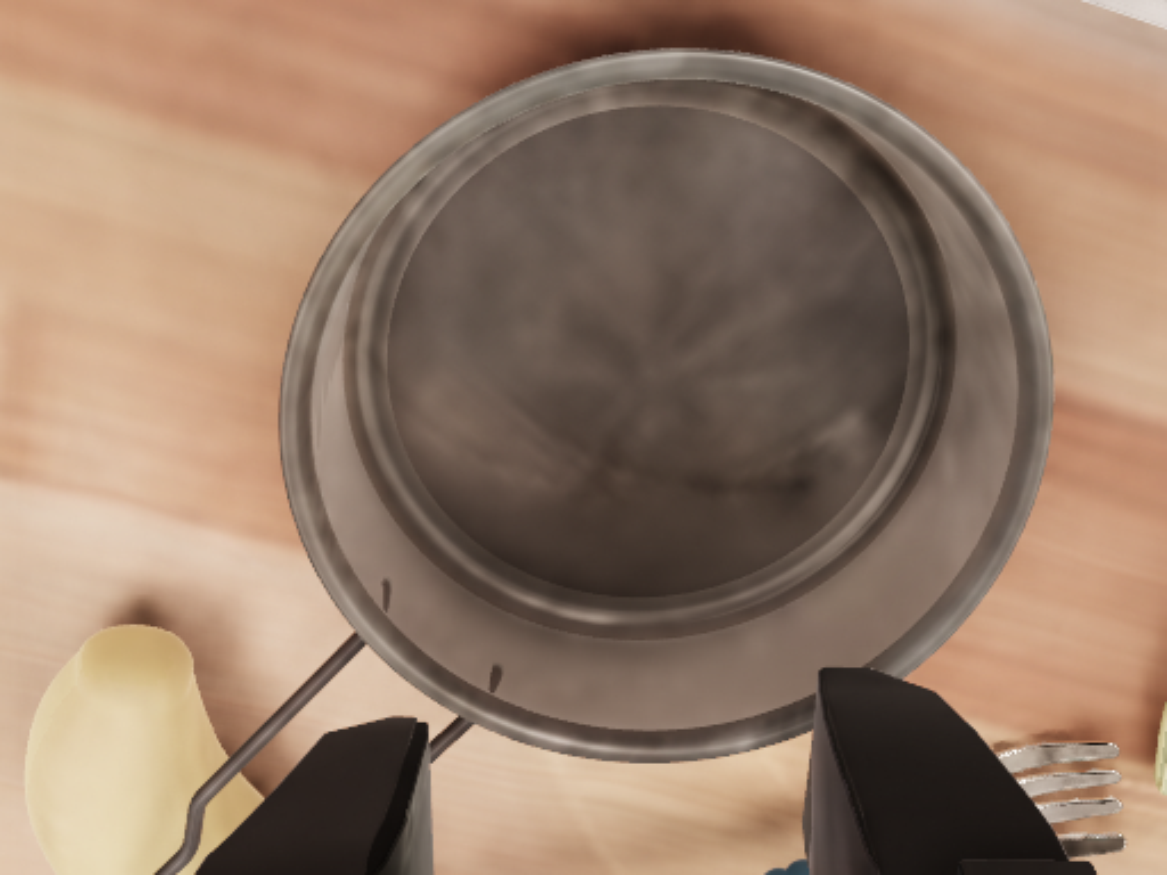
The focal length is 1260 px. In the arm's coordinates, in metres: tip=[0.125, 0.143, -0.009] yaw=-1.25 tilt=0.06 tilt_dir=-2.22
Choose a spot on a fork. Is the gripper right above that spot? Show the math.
Fork: at (1108, 750)
Where the gripper would land: (599, 523)
Gap right in the picture ~ 0.087 m
Gap up in the picture ~ -0.046 m
Picture right, in the arm's axes = (cos(yaw), sin(yaw)) = (cos(-1.25), sin(-1.25)) = (0.315, -0.949)
Picture up, in the arm's axes = (-sin(yaw), cos(yaw)) = (0.949, 0.315)
Move = gap right * picture right + gap up * picture up = 0.087 * (0.315, -0.949) + (-0.046) * (0.949, 0.315) = (-0.016, -0.097) m
Target = tip + move = (0.125, 0.143) + (-0.016, -0.097) = (0.109, 0.046) m
Length of the move = sqrt((-0.016)**2 + (-0.097)**2) = 0.098 m
Lined up (within 0.02 m)? 0.098 >= 0.02, so no
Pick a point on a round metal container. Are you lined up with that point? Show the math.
Round metal container: at (789, 450)
Where the gripper would land: (599, 523)
Gap right in the picture ~ 0.029 m
Gap up in the picture ~ 0.011 m
Picture right, in the arm's axes = (cos(yaw), sin(yaw)) = (cos(-1.25), sin(-1.25)) = (0.315, -0.949)
Picture up, in the arm's axes = (-sin(yaw), cos(yaw)) = (0.949, 0.315)
Move = gap right * picture right + gap up * picture up = 0.029 * (0.315, -0.949) + 0.011 * (0.949, 0.315) = (0.020, -0.024) m
Target = tip + move = (0.125, 0.143) + (0.020, -0.024) = (0.145, 0.119) m
Length of the move = sqrt(0.020**2 + (-0.024)**2) = 0.031 m
Lined up (within 0.02 m)? 0.031 >= 0.02, so no
